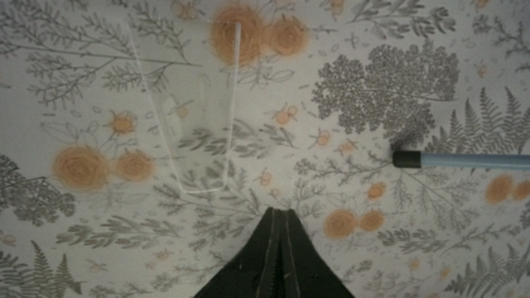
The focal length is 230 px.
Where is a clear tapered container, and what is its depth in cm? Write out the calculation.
Pixel: (171, 70)
Endpoints: (183, 15), (183, 191)
Size in the image = 191 - 15 = 176 px
True size ≈ 13.7 cm
Depth = focal length × true size / size in the image = 230 × 13.7 / 176 = 17.9 cm
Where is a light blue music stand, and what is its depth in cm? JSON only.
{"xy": [448, 158], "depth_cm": 20.5}
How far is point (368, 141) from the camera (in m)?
0.232
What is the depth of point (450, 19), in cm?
21.0
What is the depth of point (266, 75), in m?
0.195
